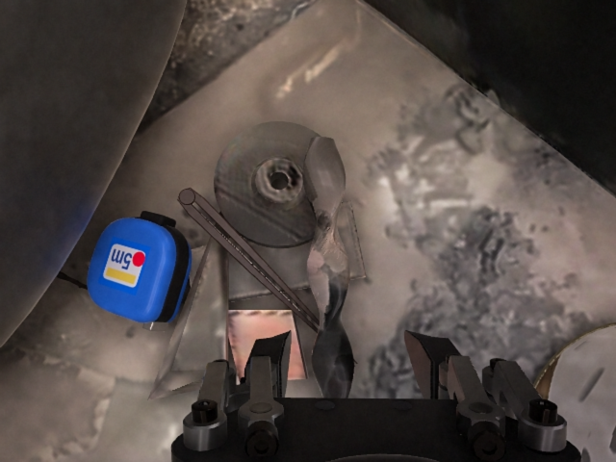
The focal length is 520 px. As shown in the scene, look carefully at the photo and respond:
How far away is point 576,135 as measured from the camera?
12.57 inches

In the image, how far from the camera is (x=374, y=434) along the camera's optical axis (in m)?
0.123

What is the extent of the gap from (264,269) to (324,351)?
0.063m

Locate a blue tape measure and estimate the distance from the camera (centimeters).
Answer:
(141, 284), 30.6 centimeters

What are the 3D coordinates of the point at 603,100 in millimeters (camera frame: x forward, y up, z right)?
(279, 71, 160)

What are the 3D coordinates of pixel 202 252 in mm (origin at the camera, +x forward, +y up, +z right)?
(335, -14, -68)

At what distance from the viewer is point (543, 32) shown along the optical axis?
27.0 centimetres

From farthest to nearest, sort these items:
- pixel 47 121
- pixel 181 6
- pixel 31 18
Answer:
pixel 181 6 → pixel 47 121 → pixel 31 18

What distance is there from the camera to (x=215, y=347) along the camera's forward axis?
1.020ft

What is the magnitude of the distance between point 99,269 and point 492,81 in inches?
10.90

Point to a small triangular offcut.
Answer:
(200, 319)

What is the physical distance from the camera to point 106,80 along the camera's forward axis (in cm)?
24.2

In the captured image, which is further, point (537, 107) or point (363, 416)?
point (537, 107)

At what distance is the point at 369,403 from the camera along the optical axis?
0.139m

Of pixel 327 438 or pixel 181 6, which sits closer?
pixel 327 438

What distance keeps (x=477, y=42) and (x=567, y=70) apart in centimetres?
5.8

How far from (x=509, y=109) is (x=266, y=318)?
8.40 inches

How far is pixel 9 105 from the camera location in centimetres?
19.2

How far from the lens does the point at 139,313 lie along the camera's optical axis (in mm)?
302
